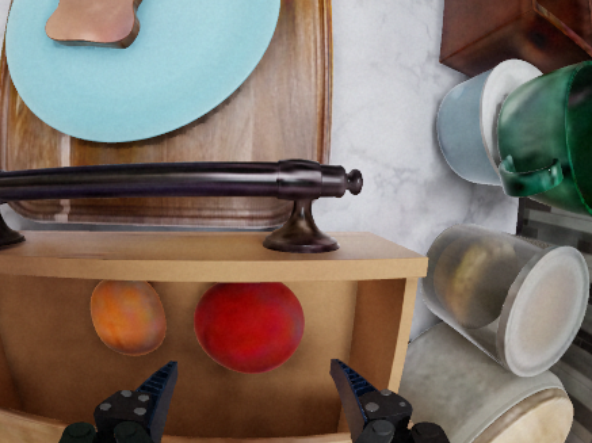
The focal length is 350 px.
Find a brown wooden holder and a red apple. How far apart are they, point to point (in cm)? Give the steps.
Brown wooden holder: at (473, 22), depth ≈ 21.5 cm
Red apple: at (245, 321), depth ≈ 22.7 cm
Gap across the image ≈ 30.9 cm
Depth gap = 22.7 - 21.5 = 1.2 cm
Distance = sqrt(gap across the image^2 + depth gap^2) = sqrt(30.9^2 + 1.2^2) = 30.9 cm
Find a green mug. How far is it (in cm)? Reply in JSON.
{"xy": [550, 138], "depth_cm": 14.8}
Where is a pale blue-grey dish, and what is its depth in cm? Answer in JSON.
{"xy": [458, 152], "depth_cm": 26.0}
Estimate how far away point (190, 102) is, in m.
0.256
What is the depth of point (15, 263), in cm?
17.8
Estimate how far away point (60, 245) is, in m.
0.212
